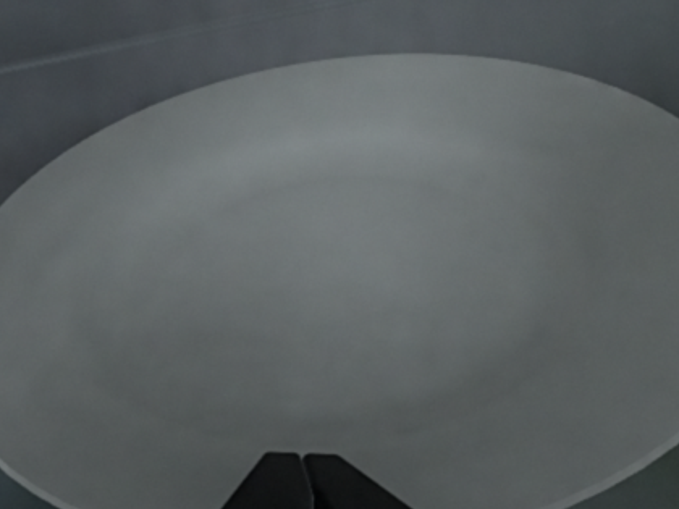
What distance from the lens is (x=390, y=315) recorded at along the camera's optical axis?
0.18 m

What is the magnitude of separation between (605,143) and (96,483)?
5.08 inches

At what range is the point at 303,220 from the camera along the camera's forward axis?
0.700ft

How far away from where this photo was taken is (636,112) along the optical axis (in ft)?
0.70

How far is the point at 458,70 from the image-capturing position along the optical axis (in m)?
0.24

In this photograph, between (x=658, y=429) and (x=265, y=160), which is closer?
(x=658, y=429)

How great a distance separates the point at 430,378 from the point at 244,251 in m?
0.06

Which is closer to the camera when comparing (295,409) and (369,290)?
(295,409)

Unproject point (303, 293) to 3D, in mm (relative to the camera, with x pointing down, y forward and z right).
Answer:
(8, 192, -8)

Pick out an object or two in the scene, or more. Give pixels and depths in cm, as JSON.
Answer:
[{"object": "white round plate", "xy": [270, 288], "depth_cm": 19.4}]

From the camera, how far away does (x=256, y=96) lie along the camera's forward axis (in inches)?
9.62

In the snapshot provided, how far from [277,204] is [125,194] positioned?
0.04 m

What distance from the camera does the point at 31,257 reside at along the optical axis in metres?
0.20

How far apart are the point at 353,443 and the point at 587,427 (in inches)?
1.39

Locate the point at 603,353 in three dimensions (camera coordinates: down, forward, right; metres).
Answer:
(0.016, 0.159, 0.042)

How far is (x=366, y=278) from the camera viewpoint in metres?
0.19

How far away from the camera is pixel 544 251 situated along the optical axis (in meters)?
0.20

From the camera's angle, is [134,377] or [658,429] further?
[134,377]
